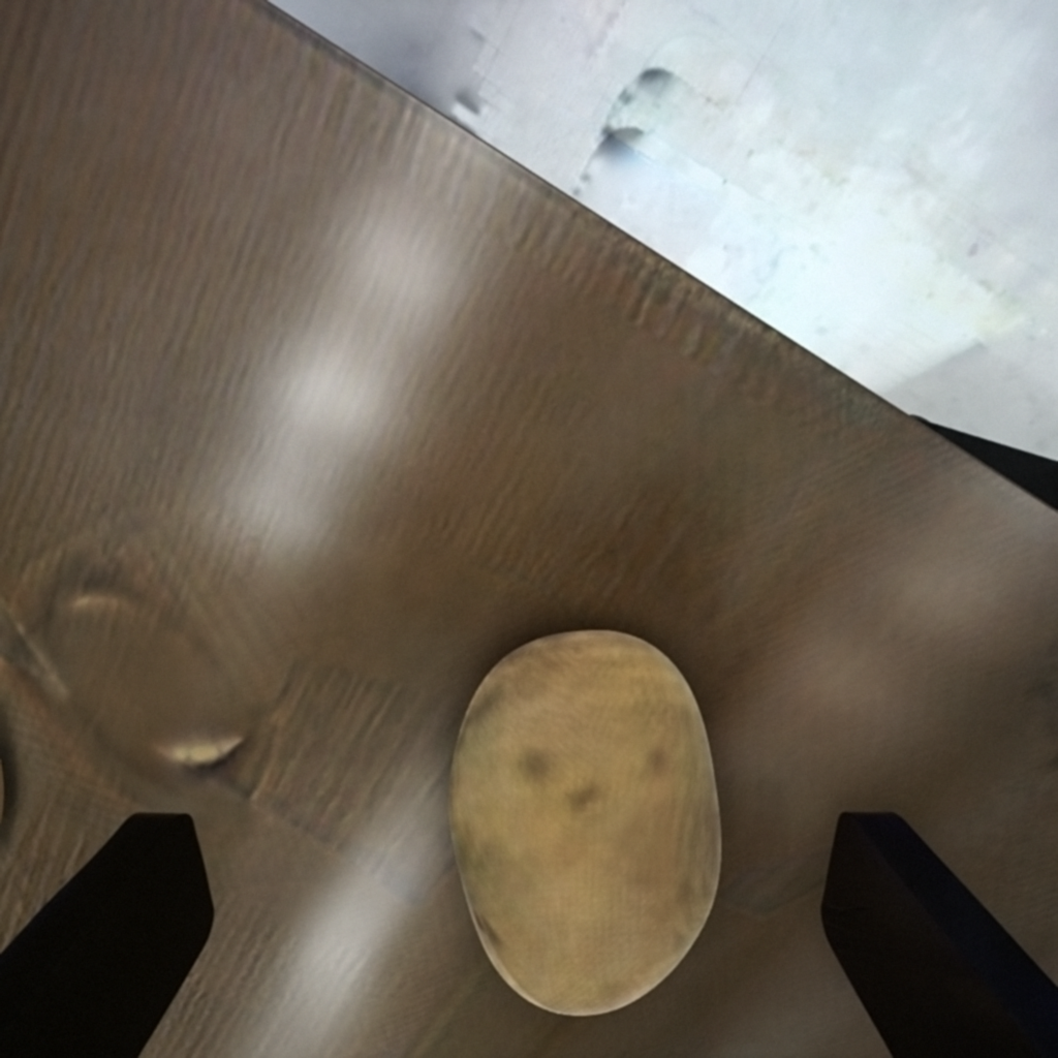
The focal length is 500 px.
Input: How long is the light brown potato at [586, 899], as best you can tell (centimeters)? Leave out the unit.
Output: 5.3
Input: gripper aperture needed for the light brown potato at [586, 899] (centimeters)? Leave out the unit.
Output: 3.7
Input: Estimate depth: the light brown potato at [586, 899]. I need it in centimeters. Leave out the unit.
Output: 6.3
